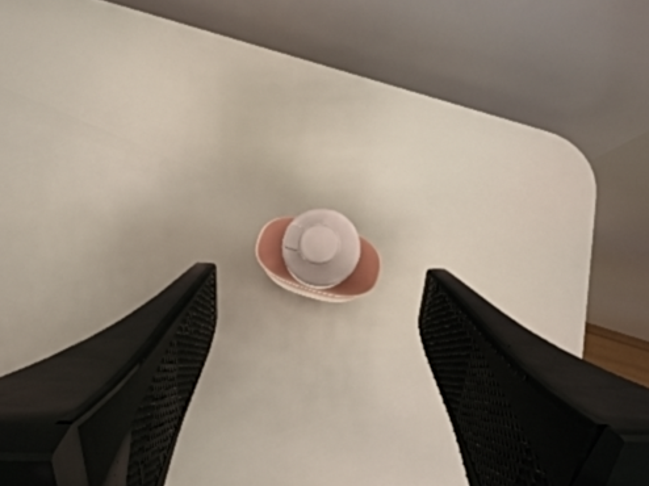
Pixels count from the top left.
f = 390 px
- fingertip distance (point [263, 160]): 14 cm
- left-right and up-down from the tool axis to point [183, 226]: left: 8 cm, then down: 3 cm
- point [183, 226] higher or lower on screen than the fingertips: higher
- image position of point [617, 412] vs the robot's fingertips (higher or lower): lower
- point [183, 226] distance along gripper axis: 11 cm
